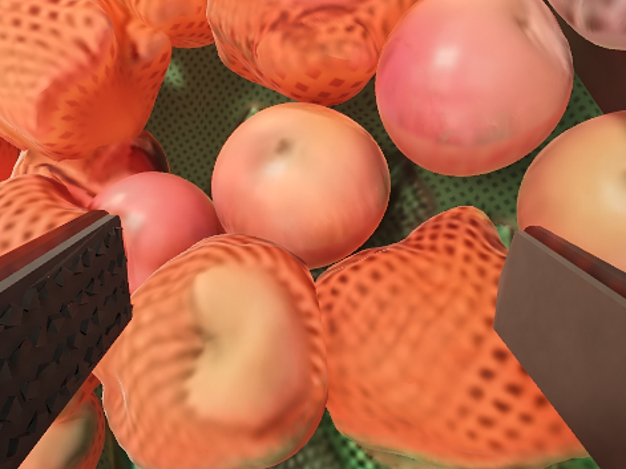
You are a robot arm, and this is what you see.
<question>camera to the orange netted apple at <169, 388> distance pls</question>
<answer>0.136 m.</answer>
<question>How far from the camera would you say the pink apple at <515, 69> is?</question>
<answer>0.142 m.</answer>
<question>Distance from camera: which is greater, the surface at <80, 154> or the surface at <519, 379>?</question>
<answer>The surface at <80, 154>.</answer>
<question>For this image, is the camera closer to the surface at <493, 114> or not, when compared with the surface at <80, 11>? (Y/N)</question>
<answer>Y.</answer>
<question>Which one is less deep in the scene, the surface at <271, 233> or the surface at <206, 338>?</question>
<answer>The surface at <206, 338>.</answer>
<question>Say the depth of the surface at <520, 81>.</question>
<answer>0.143 m.</answer>
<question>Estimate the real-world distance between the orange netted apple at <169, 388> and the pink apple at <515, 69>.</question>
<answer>0.160 m.</answer>
